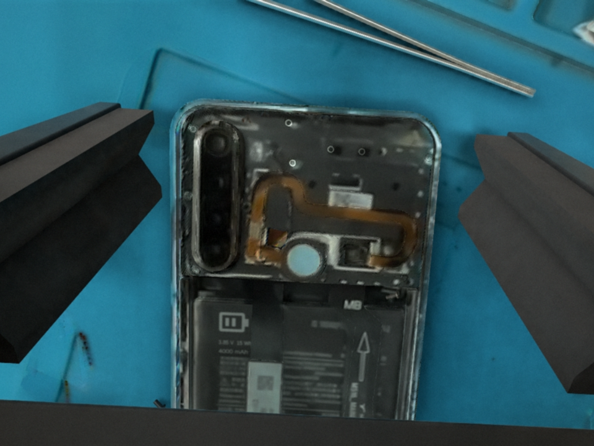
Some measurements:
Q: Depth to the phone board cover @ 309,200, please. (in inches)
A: about 4.8 in
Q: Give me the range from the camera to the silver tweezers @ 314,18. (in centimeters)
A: about 11.1 cm
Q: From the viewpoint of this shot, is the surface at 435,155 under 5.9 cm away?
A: no
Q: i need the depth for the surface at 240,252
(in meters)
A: about 0.124 m
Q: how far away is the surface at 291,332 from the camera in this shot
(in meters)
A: about 0.129 m
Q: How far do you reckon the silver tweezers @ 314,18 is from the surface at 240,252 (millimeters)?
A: about 65 mm
